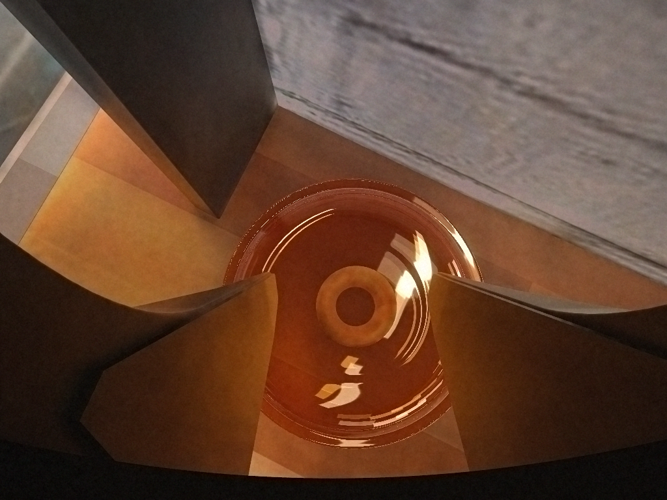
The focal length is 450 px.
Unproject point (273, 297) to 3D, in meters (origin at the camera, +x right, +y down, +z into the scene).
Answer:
(-0.016, 0.013, 0.124)

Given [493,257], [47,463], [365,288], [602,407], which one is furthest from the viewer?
[493,257]

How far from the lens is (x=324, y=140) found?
15.8 cm

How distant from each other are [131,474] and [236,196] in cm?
14.5

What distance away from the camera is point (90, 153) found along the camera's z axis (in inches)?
6.21

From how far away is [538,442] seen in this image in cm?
6.7

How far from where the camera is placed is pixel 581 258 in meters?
0.15

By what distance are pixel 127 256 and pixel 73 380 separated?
5.01 inches

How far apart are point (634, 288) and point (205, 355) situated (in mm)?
147

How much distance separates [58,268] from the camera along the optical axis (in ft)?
0.50

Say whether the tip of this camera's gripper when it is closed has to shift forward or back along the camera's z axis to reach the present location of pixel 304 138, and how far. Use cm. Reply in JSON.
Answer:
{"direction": "forward", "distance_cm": 2.9}

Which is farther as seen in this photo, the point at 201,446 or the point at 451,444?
the point at 451,444

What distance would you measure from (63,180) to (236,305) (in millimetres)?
113

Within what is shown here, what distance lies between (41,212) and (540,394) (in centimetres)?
16.3

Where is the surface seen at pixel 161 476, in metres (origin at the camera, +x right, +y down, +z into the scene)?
(-0.006, 0.008, 0.016)

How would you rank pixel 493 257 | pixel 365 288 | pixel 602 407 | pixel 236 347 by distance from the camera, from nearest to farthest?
pixel 602 407
pixel 236 347
pixel 365 288
pixel 493 257

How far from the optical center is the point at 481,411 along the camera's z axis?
0.09 metres

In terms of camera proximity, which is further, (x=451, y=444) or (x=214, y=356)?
(x=451, y=444)

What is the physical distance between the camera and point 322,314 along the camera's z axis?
0.408 ft

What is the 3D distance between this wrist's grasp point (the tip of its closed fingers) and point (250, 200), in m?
0.05

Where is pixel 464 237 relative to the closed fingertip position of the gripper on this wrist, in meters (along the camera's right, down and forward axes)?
(0.039, -0.014, 0.024)

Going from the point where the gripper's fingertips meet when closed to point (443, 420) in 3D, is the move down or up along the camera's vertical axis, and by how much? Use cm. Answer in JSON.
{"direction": "down", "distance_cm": 4.5}

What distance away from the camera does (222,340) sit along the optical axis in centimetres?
7.3

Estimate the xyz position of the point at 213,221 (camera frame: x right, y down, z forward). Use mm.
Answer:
(-41, -10, 154)

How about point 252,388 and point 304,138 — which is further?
point 304,138

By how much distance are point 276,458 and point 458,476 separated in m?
0.14

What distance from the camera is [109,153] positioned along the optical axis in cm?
15.8
